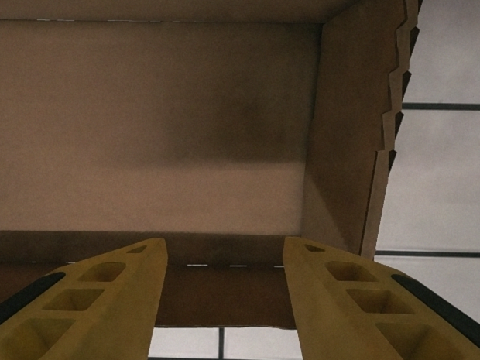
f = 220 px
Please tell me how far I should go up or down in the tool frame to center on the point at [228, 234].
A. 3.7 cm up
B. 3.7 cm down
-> B.
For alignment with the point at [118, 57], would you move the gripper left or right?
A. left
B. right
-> A.
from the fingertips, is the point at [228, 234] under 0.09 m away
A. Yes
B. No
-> A.
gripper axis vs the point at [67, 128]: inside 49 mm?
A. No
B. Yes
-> A.
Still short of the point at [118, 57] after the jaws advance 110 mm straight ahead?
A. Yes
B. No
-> B.
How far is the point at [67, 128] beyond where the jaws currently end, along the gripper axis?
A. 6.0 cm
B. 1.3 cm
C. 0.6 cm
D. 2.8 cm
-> A.
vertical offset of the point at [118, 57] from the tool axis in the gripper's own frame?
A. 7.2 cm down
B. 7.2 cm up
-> B.
